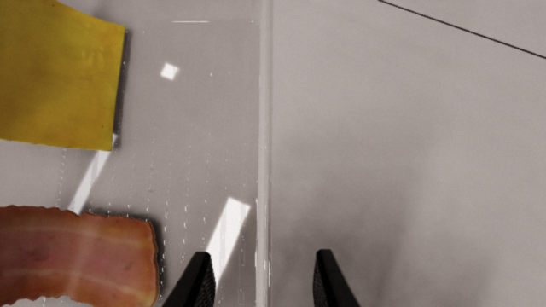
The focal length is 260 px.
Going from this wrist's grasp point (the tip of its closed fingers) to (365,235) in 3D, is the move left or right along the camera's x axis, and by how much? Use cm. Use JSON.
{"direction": "right", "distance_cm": 5.6}

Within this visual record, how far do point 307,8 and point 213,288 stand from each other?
16.9 centimetres

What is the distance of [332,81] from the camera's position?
0.164m

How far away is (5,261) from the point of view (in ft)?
0.402

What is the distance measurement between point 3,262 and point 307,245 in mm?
147

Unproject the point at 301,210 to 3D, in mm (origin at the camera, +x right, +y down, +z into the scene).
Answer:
(17, 33, 152)

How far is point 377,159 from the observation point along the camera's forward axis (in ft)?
0.513

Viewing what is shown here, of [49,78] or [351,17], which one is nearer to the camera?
[49,78]

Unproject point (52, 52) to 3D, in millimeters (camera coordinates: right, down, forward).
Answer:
(-119, -54, 141)

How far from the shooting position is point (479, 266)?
0.146 meters

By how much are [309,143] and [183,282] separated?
0.329 feet

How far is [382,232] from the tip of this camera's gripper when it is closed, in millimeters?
79

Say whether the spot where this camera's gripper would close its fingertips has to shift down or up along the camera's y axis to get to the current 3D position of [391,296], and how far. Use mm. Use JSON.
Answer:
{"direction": "down", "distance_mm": 33}

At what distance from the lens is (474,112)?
0.524 feet

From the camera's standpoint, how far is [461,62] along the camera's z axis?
16.5 centimetres

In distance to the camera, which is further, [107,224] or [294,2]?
[294,2]

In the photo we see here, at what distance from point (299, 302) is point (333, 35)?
16.1cm

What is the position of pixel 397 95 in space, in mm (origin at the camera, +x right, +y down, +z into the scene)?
(77, -36, 162)

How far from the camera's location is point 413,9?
17.0 cm

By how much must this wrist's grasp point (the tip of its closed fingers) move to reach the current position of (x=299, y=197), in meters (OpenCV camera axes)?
(0.019, -0.020, 0.047)

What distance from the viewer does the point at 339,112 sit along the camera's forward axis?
161 millimetres

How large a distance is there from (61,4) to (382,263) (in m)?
0.231

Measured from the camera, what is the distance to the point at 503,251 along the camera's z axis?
0.147 meters

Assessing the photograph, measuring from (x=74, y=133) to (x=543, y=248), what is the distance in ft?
0.880

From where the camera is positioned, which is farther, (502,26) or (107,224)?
(502,26)
